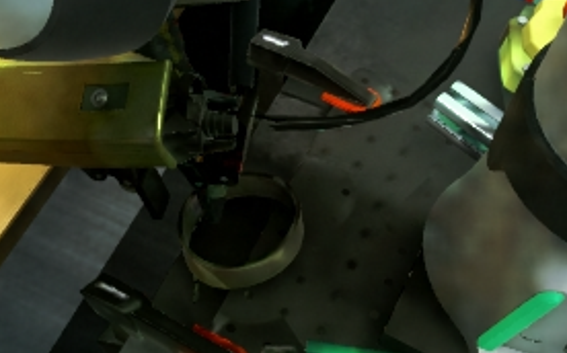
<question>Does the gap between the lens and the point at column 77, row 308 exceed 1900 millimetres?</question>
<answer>no</answer>
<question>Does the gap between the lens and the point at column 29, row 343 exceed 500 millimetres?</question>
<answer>yes</answer>
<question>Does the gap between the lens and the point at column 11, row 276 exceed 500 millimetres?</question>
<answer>yes</answer>
